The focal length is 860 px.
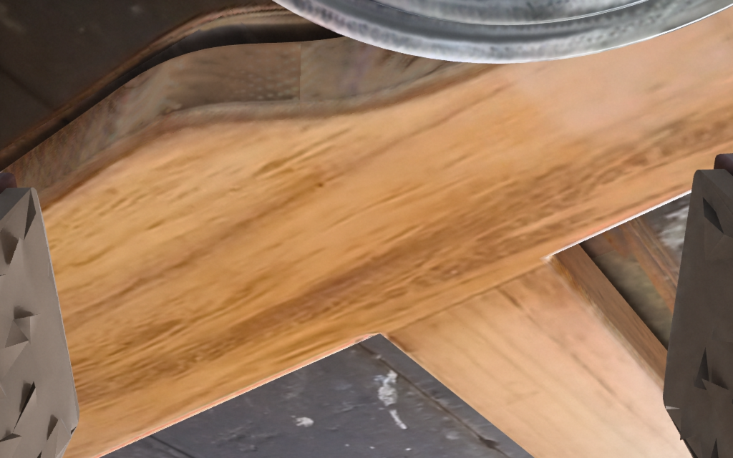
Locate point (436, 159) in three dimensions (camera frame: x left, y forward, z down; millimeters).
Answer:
(-21, 257, -21)

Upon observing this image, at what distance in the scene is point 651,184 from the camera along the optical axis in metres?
0.27

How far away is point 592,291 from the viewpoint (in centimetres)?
31.9

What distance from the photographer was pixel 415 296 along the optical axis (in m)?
0.30

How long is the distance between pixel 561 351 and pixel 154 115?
17.9cm

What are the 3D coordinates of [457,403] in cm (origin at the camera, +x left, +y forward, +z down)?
(-4.8, 45.3, 9.2)

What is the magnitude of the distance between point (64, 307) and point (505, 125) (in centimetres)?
16.8

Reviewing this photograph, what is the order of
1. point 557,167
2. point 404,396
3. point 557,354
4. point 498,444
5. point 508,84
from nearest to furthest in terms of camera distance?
point 508,84 → point 557,167 → point 557,354 → point 404,396 → point 498,444

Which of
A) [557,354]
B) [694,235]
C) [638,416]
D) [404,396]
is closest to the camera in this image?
[694,235]

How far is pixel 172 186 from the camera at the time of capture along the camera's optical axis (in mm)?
263

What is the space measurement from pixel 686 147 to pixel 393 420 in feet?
0.85

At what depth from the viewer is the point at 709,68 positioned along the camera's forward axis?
0.768 ft

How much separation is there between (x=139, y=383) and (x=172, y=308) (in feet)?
0.17

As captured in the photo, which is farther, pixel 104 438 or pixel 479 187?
pixel 104 438

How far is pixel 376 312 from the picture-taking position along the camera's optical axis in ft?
1.02

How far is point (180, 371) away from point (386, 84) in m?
0.16

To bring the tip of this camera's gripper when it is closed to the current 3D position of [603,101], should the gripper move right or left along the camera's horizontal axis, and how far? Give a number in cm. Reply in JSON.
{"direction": "right", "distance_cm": 6.7}

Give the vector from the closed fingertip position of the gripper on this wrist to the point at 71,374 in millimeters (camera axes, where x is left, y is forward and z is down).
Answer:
(26, 2, 7)

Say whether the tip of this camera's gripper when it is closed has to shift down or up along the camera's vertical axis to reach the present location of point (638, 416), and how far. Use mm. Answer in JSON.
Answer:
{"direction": "down", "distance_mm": 75}

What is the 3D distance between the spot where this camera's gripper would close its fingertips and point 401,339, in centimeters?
25.5

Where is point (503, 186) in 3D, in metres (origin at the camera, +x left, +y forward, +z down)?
(-0.042, 0.266, -0.013)

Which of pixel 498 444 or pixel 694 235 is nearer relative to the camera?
pixel 694 235

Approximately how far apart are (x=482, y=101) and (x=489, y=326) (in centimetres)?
10.7

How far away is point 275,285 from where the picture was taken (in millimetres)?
299

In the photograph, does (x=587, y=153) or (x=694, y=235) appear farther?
(x=587, y=153)

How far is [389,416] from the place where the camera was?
1.515 ft

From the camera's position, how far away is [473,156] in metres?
0.26
